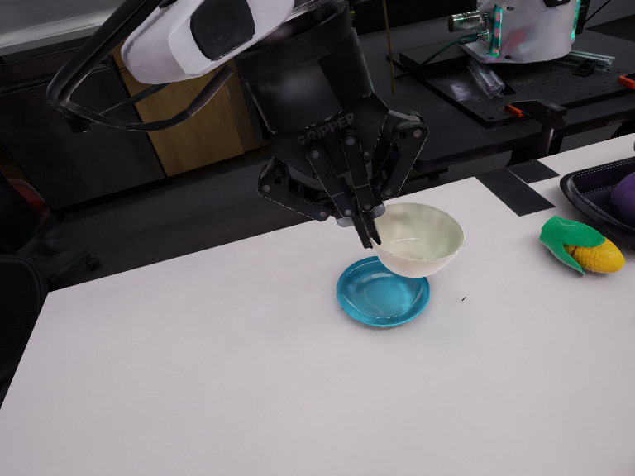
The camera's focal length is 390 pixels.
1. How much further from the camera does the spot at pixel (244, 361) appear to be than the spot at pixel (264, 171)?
9cm.
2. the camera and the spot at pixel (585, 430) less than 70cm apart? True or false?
True.
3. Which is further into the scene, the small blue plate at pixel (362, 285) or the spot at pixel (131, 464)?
The small blue plate at pixel (362, 285).
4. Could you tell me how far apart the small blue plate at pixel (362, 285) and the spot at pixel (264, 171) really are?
20cm.
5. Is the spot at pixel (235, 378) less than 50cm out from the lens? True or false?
True.
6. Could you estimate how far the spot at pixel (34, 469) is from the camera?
33cm.
